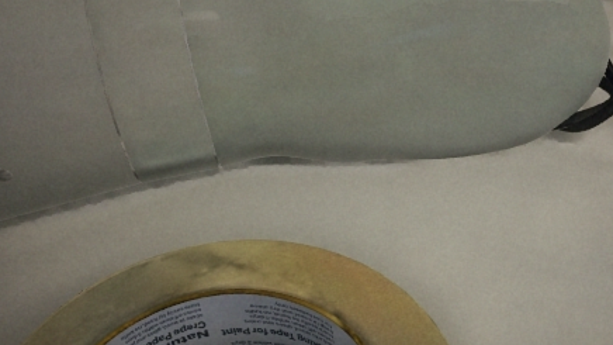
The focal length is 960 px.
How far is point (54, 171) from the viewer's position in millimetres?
287

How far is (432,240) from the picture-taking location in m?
0.286

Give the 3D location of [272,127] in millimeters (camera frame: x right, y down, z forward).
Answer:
(-10, -14, 295)

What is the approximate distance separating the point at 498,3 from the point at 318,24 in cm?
5.1

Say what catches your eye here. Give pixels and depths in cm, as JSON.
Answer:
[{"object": "beige tape roll", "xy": [370, 320], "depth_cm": 23.7}]

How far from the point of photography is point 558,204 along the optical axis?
290mm

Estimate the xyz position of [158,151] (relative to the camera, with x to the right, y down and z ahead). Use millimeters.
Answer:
(-45, -6, 293)

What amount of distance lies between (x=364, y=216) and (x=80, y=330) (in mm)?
94

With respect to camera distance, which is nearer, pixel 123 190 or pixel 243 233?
pixel 243 233

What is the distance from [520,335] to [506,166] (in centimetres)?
6.7

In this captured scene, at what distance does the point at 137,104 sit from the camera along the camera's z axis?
11.04 inches

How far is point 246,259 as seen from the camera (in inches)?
10.11

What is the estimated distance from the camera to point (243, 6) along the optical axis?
279 mm

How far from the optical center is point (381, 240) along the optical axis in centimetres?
28.8

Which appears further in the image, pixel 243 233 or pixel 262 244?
pixel 243 233

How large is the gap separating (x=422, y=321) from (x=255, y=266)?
4.8 centimetres

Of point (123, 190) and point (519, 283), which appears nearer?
point (519, 283)

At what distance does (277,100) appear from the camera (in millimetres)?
287
